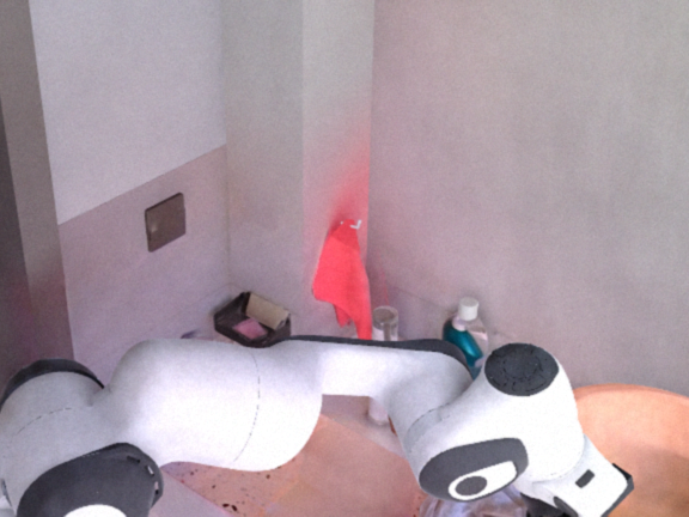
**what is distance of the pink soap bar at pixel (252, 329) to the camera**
~2.20 m

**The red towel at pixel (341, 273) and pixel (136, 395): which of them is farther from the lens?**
the red towel at pixel (341, 273)

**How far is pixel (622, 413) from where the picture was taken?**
~1.56 m

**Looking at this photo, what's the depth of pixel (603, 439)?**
~1.57 m

